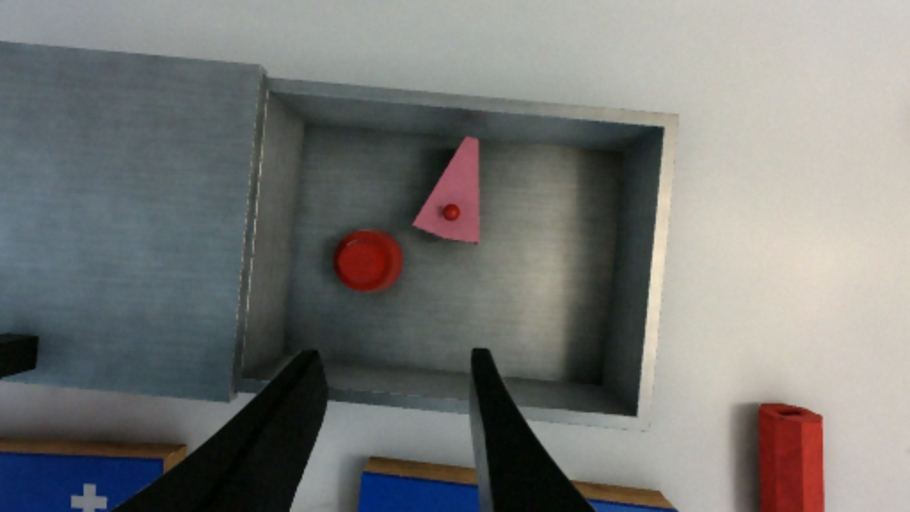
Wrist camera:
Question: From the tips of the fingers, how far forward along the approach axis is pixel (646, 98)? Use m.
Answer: 0.131 metres.

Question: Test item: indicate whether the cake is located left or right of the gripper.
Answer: Right.

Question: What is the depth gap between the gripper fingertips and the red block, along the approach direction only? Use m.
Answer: 0.027 metres.

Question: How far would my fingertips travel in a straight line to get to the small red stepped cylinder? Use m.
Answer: 0.067 metres.

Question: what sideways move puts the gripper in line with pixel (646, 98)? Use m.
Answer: Right by 0.124 metres.

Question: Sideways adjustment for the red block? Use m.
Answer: Right by 0.186 metres.

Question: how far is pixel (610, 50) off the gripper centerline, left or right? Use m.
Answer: Right by 0.104 metres.

